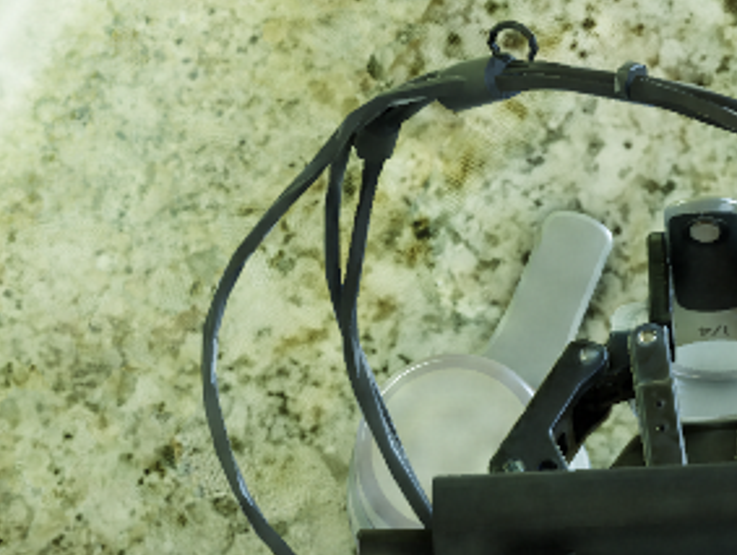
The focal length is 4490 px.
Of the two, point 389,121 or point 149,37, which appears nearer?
point 389,121

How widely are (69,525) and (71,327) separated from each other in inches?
2.80

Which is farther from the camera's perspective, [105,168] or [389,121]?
[105,168]

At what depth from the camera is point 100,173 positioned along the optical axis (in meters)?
1.602

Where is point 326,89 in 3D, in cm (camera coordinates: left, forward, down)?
(1.5, 160.2, -6.7)

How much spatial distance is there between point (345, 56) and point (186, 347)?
0.120 meters

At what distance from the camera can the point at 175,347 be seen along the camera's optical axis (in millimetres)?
1585

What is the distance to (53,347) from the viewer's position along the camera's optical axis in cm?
158.9

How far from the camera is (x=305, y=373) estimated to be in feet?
5.181

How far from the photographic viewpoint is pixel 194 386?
158.1cm

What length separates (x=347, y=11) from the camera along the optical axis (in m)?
1.608

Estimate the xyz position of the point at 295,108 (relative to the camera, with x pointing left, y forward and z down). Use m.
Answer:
(0.026, 1.601, -0.060)

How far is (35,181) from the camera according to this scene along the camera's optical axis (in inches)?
63.11

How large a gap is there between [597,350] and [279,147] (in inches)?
10.73

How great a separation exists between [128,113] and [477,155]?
4.97 inches

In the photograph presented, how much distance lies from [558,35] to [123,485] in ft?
0.731

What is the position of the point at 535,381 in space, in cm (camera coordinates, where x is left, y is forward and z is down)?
(-5.8, 156.4, 3.6)

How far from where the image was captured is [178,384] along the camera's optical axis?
158.2 centimetres

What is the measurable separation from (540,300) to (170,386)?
0.134 m

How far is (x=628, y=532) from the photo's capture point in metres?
1.209

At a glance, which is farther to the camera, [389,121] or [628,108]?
[628,108]
